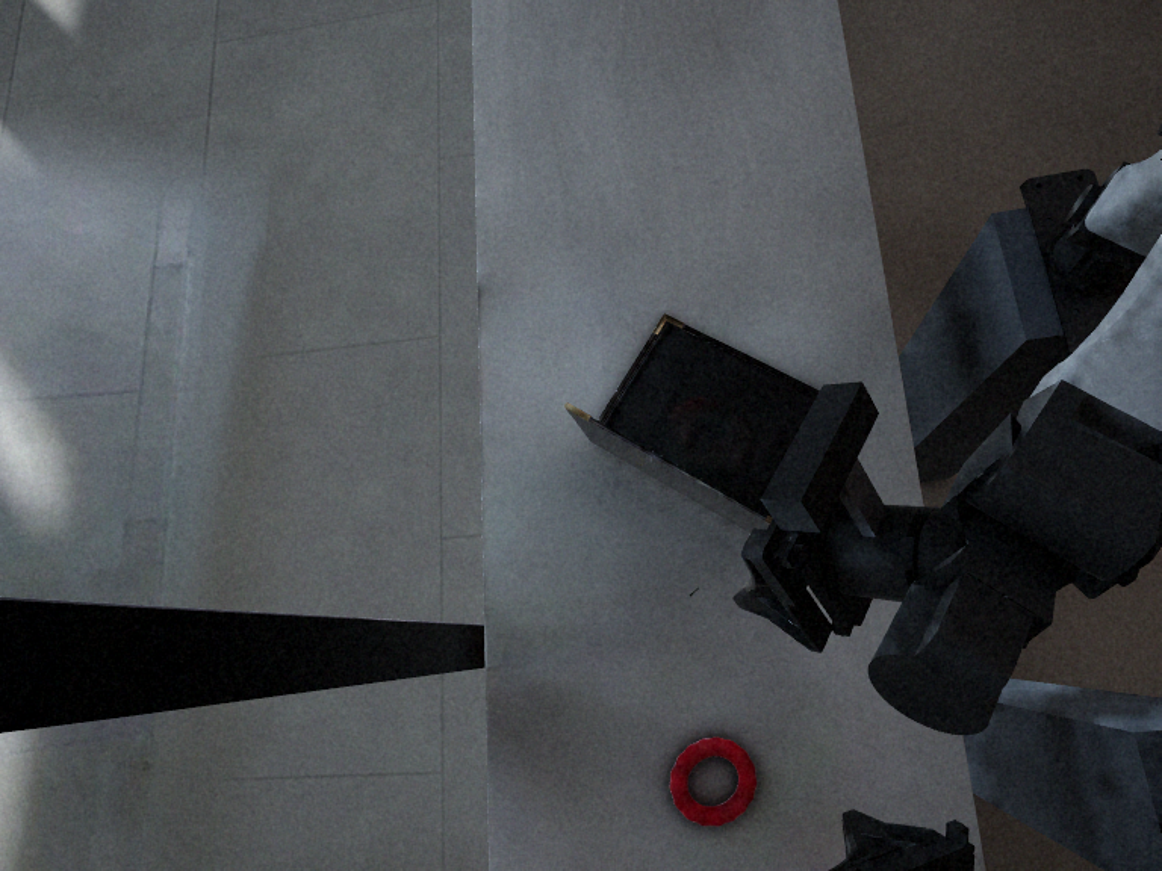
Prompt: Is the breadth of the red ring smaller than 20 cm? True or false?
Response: true

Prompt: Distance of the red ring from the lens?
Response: 73 cm

